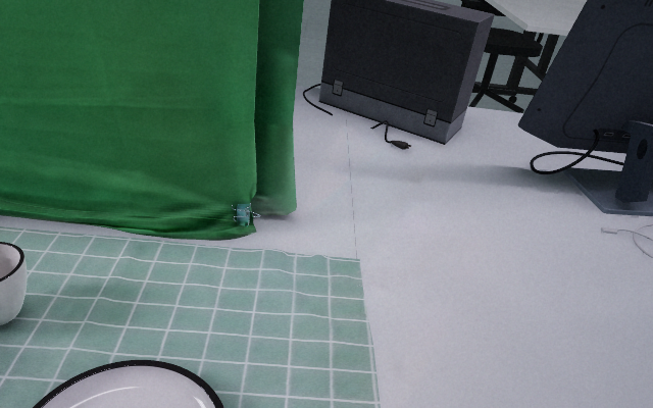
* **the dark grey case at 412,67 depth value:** 106.2 cm
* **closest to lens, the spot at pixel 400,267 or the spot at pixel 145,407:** the spot at pixel 145,407
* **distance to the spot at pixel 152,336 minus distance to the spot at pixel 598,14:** -20.1 cm
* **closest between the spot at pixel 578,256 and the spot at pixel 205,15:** the spot at pixel 205,15
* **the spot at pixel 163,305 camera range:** 60.9 cm
